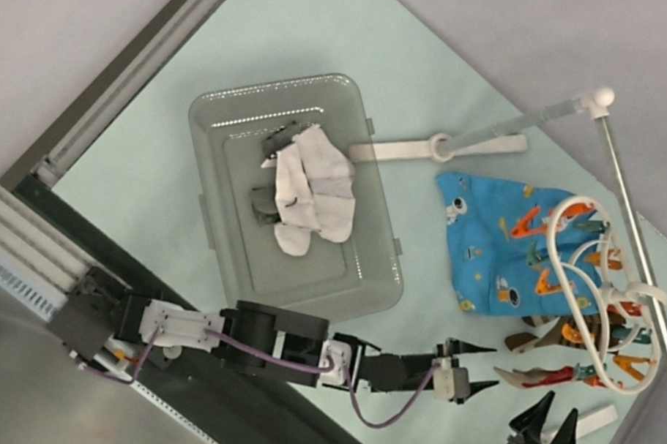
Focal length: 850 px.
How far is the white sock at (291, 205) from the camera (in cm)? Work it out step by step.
Physical size ~ 19.6 cm
Opposite edges: (277, 151), (304, 254)
Apparent size = sqrt((304 - 277)**2 + (254 - 151)**2) = 106 px
Depth = focal length * physical size / apparent size = 850 * 19.6 / 106 = 157.2 cm
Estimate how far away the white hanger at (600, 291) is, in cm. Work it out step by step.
Physical size ~ 31.2 cm
Opposite edges: (561, 201), (644, 389)
Apparent size = sqrt((644 - 561)**2 + (389 - 201)**2) = 206 px
Depth = focal length * physical size / apparent size = 850 * 31.2 / 206 = 128.7 cm
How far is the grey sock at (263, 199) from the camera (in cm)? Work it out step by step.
Physical size ~ 6.6 cm
Opposite edges: (261, 187), (267, 223)
Apparent size = sqrt((267 - 261)**2 + (223 - 187)**2) = 36 px
Depth = focal length * physical size / apparent size = 850 * 6.6 / 36 = 155.8 cm
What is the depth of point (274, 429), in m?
1.469
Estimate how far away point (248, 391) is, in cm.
146.6
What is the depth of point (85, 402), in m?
1.392
